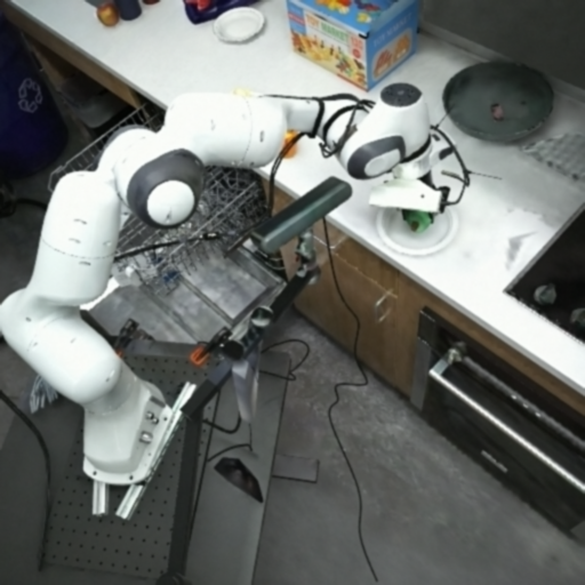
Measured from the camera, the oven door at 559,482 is 1.46 m away.
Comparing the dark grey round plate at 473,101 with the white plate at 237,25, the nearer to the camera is the dark grey round plate.
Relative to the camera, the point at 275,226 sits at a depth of 0.90 m.
